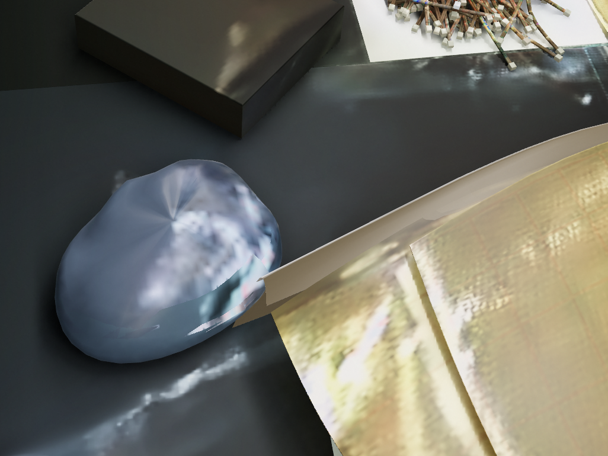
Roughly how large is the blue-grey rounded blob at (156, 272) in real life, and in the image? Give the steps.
Physical span ≈ 12.6 cm
Opposite edges: (75, 346), (250, 188)
Span in pixels = sqrt((250 - 75)^2 + (346 - 188)^2) = 236 px
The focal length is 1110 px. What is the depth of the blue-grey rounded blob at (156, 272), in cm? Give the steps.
Depth = focal length * physical span / span in pixels = 1110 * 12.6 / 236 = 59.3 cm
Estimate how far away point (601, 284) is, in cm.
54.7
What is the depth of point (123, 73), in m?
0.700
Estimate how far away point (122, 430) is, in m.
0.545
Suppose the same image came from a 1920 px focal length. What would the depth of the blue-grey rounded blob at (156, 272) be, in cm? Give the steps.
Depth = focal length * physical span / span in pixels = 1920 * 12.6 / 236 = 102.5 cm
